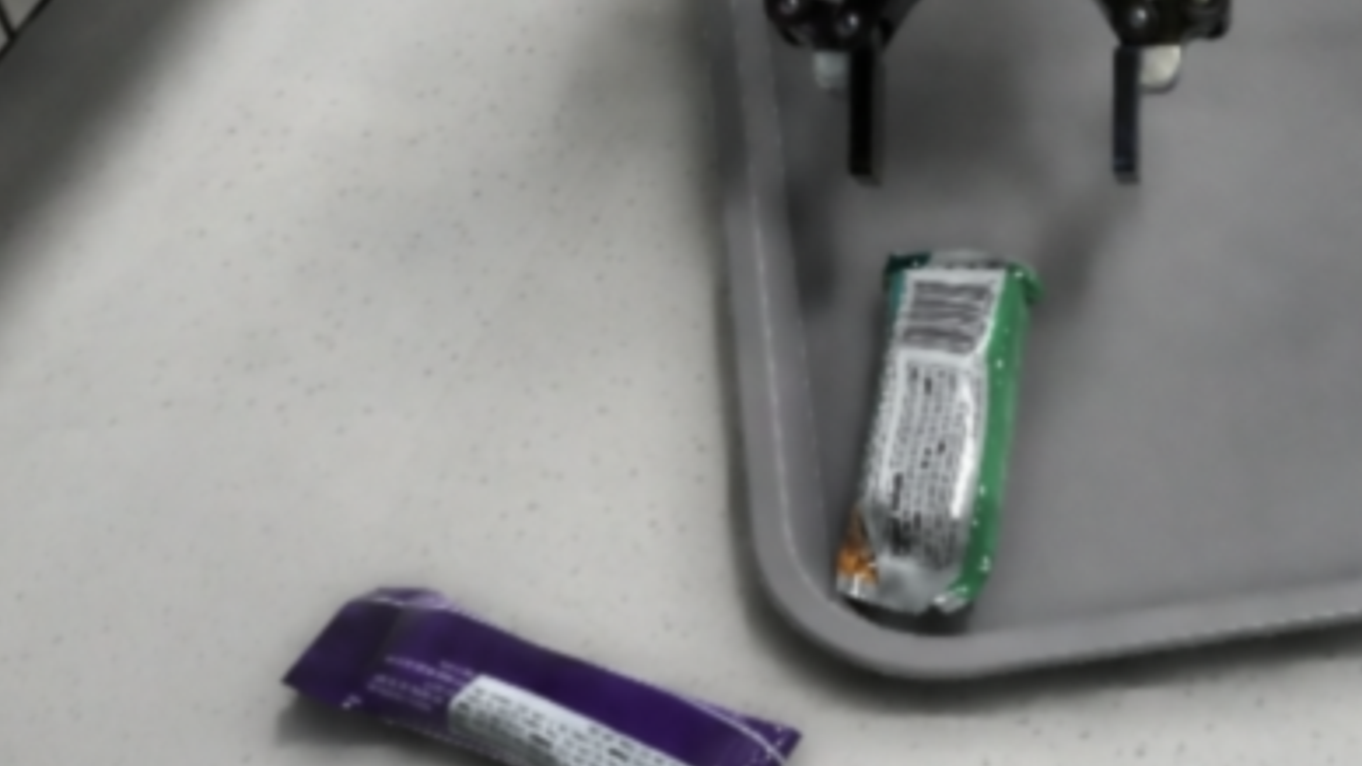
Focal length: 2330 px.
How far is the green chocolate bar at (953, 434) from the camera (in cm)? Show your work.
True span ≈ 4.1 cm
Endpoints: (872, 419), (1011, 445)
Apparent span = √((1011 − 872)² + (445 − 419)²) = 141 px
Distance from the camera = focal length × true span ÷ apparent span = 2330 × 4.1 ÷ 141 = 67.8 cm
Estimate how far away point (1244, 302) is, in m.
0.728
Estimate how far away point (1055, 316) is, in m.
0.729
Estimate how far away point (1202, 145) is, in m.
0.776
